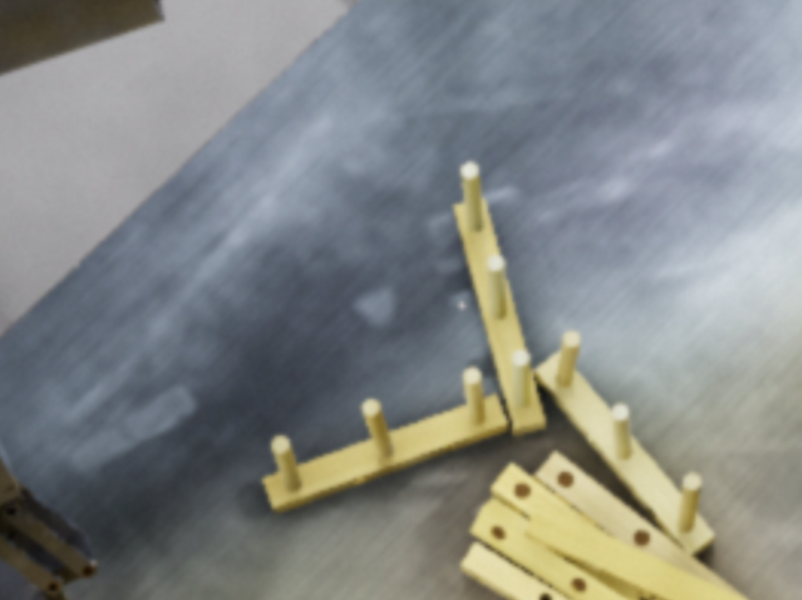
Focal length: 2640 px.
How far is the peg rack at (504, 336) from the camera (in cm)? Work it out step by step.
Physical size ≈ 15.4 cm
Opposite edges: (460, 168), (531, 432)
Size in pixels = √((531 − 460)² + (432 − 168)²) = 273 px
Distance from the camera = focal length × physical size ÷ size in pixels = 2640 × 15.4 ÷ 273 = 148.9 cm
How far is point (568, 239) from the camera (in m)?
1.499
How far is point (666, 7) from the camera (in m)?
1.544
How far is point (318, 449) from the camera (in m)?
1.454
